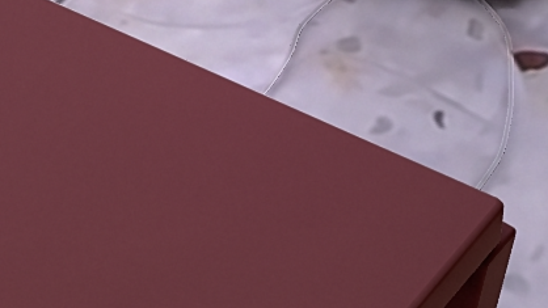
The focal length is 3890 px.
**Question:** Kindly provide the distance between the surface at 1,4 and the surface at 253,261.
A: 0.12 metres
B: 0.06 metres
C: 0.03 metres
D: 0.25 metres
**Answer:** D

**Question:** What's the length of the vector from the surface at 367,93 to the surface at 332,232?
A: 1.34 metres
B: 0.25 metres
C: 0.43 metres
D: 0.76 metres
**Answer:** D

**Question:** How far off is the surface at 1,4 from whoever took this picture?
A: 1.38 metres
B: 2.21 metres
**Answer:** B

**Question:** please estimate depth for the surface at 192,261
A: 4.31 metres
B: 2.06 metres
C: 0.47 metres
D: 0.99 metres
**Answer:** B

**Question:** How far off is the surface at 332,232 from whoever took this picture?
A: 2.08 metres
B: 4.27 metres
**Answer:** A

